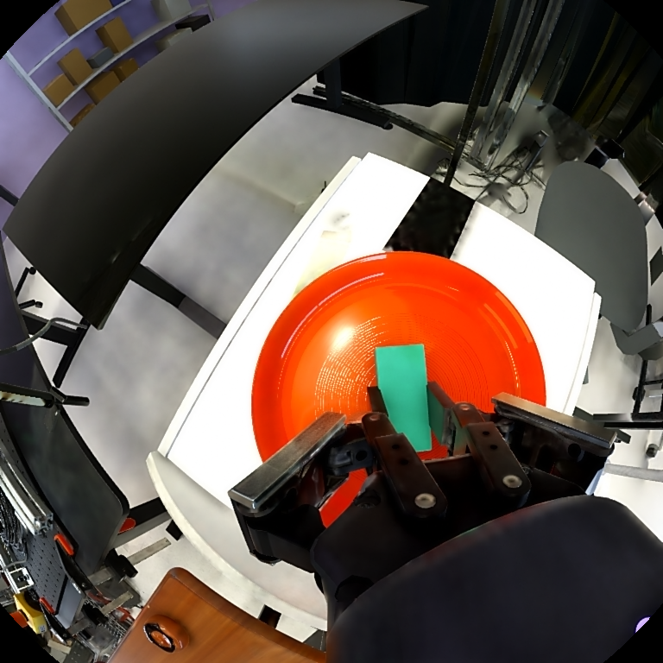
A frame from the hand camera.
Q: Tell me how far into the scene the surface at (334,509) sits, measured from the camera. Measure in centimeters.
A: 16.0 centimeters.
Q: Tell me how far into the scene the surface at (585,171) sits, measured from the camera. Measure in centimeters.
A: 64.1 centimeters.
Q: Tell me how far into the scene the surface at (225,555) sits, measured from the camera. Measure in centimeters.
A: 12.3 centimeters.
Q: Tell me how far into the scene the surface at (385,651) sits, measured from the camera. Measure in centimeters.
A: 2.2 centimeters.
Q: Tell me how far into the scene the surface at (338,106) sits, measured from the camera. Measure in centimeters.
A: 128.5 centimeters.
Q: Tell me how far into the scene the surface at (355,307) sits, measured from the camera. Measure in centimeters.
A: 19.3 centimeters.
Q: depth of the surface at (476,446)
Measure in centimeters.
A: 8.3 centimeters.
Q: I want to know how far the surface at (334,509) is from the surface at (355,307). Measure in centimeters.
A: 13.1 centimeters.
